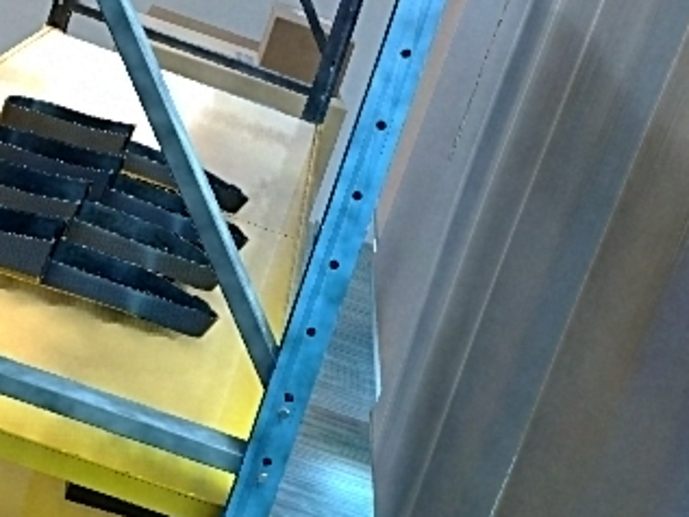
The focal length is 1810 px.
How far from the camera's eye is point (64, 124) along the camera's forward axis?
85.22 inches

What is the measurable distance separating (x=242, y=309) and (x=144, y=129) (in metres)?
1.355

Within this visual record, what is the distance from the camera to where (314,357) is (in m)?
1.244

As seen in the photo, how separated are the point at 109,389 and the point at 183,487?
17.6 centimetres

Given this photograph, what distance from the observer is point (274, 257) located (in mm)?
2109

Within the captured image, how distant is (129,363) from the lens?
155.5 centimetres

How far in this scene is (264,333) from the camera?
124.8cm

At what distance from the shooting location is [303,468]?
3.776m

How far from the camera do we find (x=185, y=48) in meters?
3.128

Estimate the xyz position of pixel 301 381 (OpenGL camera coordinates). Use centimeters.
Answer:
(-3.0, -8.5, -124.8)

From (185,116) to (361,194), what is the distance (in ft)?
5.073

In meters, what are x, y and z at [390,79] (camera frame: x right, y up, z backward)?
(0.030, 0.117, -1.201)

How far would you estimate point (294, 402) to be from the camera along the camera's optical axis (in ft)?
4.108

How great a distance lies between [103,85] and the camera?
277.6 centimetres

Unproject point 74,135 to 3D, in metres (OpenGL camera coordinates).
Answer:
(-0.322, 0.147, -2.166)
